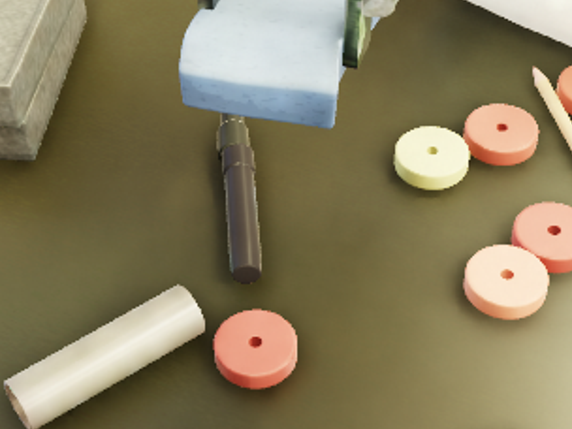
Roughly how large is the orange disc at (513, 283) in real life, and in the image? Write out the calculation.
Physical span: about 3.7 cm
Edges: (464, 274), (547, 290)
Span in pixels = sqrt((547 - 464)^2 + (290 - 274)^2) = 85 px
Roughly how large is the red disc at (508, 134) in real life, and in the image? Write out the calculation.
Physical span: about 3.7 cm
Edges: (463, 134), (538, 134)
Span in pixels = 538 - 463 = 75 px
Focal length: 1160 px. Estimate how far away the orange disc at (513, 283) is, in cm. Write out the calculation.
Distance from the camera = focal length * physical span / span in pixels = 1160 * 3.7 / 85 = 50.5 cm
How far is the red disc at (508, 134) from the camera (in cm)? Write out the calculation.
Distance from the camera = focal length * physical span / span in pixels = 1160 * 3.7 / 75 = 57.2 cm
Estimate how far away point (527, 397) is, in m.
0.495
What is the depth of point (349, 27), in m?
0.460
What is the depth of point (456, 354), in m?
0.513
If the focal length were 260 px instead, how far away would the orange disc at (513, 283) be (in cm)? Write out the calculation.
Distance from the camera = focal length * physical span / span in pixels = 260 * 3.7 / 85 = 11.3 cm
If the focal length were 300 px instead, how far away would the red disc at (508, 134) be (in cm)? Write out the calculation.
Distance from the camera = focal length * physical span / span in pixels = 300 * 3.7 / 75 = 14.8 cm
